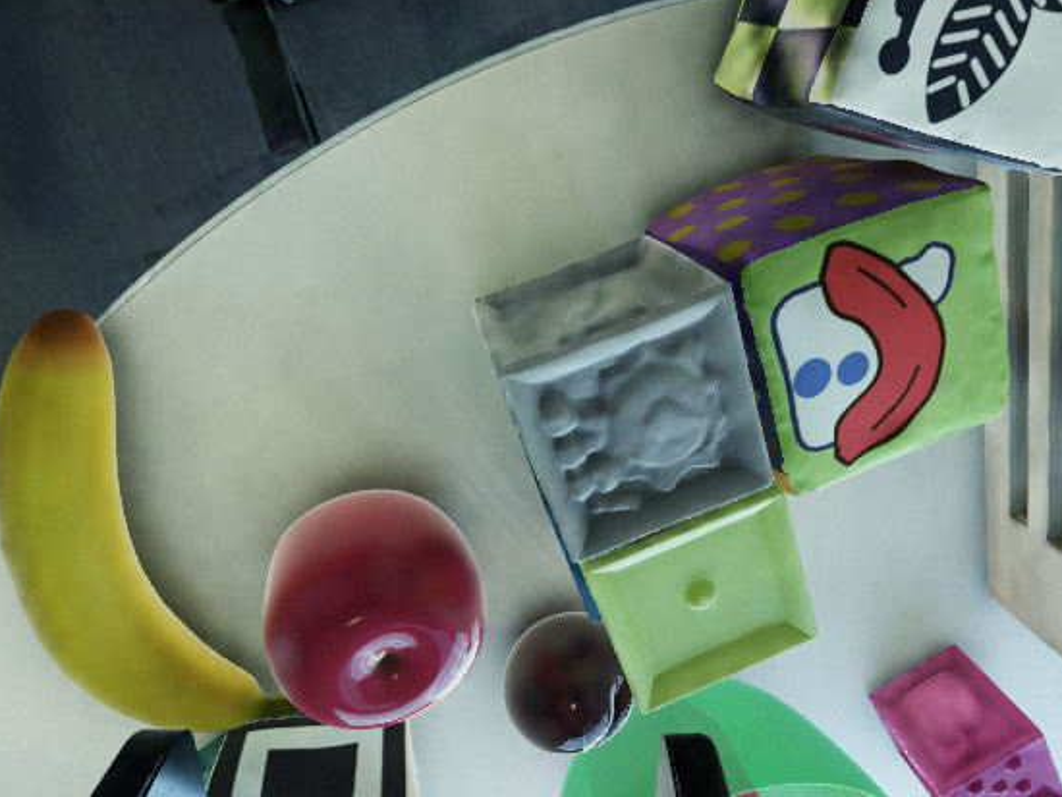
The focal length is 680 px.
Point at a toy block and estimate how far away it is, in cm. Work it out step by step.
Location: (744, 556)
Opposite edges: (610, 639), (800, 557)
Size in the image = √((800 − 610)² + (639 − 557)²) = 207 px
Real size ≈ 5.3 cm
Distance = focal length × real size / size in the image = 680 × 5.3 / 207 = 17.4 cm
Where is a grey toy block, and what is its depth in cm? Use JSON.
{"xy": [628, 396], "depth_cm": 15.1}
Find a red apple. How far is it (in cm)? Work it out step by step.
Location: (383, 608)
Opposite edges: (262, 609), (486, 609)
Size in the image = 486 − 262 = 224 px
Real size ≈ 7.2 cm
Distance = focal length × real size / size in the image = 680 × 7.2 / 224 = 21.9 cm
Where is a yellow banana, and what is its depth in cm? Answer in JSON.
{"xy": [58, 523], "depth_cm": 21.1}
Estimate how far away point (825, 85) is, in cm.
17.1
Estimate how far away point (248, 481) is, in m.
0.257
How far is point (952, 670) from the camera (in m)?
0.351
